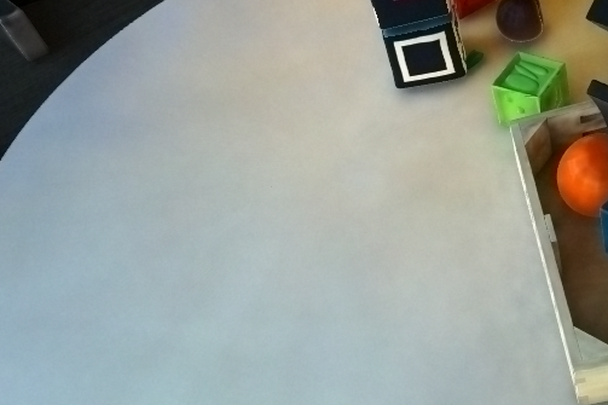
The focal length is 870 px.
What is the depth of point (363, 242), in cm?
85.6
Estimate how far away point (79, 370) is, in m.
0.855
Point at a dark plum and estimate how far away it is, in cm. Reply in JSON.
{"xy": [520, 12], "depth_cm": 93.0}
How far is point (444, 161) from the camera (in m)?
0.892
